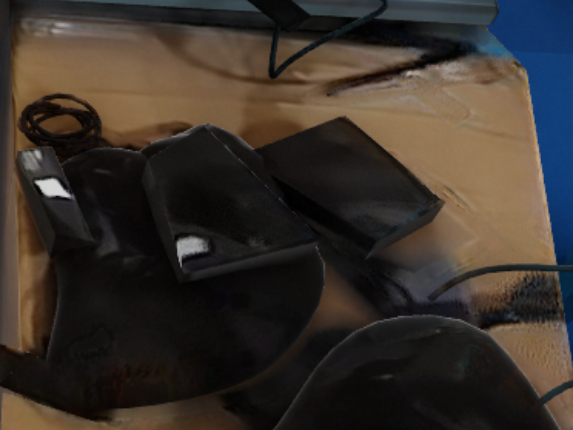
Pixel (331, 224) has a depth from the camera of 1.136 metres.
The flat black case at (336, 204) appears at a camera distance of 1.127 metres.
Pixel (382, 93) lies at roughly 1.217 metres from the camera.
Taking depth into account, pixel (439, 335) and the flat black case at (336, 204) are 0.117 metres apart.
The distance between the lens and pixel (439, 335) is 1.096 metres.
